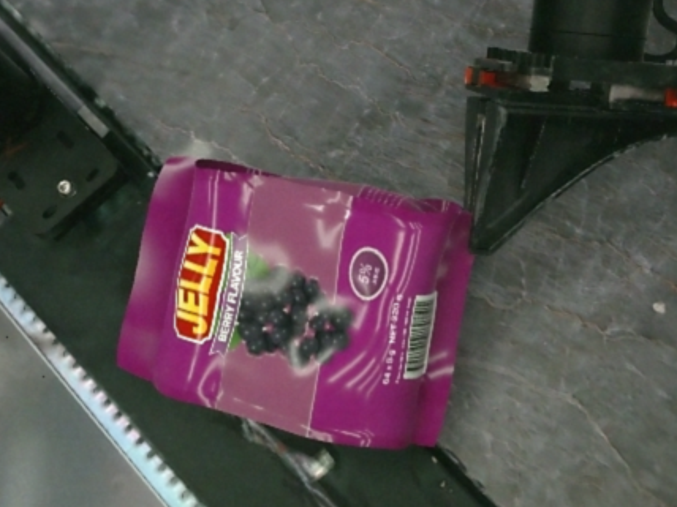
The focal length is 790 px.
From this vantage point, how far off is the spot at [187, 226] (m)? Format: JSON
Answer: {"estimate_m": 0.430}
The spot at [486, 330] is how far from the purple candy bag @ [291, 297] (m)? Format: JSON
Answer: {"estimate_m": 0.128}
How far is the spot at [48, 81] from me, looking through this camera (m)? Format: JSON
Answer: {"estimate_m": 0.587}
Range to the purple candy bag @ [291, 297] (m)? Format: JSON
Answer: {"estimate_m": 0.413}
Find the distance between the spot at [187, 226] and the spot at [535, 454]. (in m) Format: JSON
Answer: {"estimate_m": 0.232}
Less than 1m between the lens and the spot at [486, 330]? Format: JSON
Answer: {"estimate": true}
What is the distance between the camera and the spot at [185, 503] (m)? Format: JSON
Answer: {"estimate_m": 0.465}
